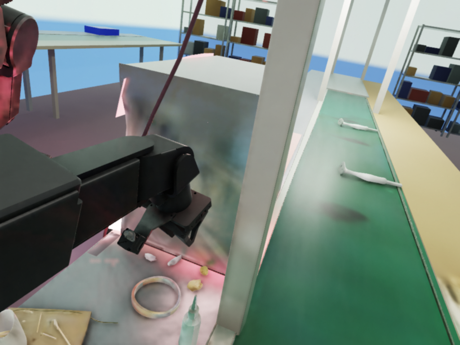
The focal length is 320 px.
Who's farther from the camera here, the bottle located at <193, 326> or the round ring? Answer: the round ring
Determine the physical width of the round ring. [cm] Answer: ~8.4 cm
